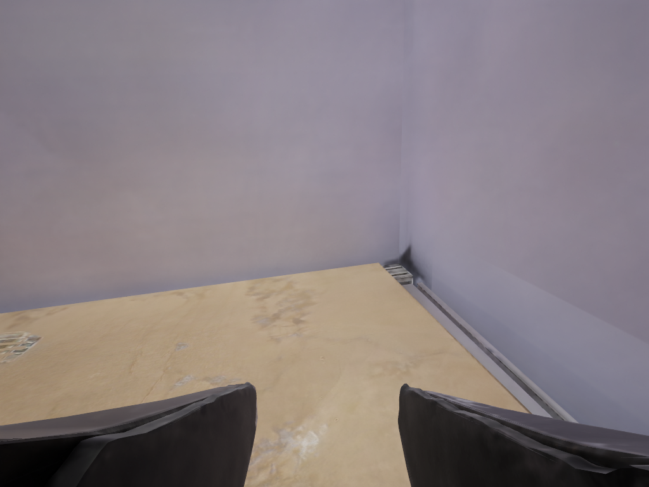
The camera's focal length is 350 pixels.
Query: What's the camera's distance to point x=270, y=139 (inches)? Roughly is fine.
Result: Approximately 24 inches.
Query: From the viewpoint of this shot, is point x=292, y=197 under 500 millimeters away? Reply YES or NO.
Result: NO.
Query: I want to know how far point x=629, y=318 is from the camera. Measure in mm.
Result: Approximately 308 millimeters.
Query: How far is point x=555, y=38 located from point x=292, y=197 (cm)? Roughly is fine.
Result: Approximately 42 centimeters.
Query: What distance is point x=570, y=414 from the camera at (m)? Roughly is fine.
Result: Approximately 0.38 meters.
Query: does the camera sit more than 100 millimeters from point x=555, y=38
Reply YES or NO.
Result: YES.
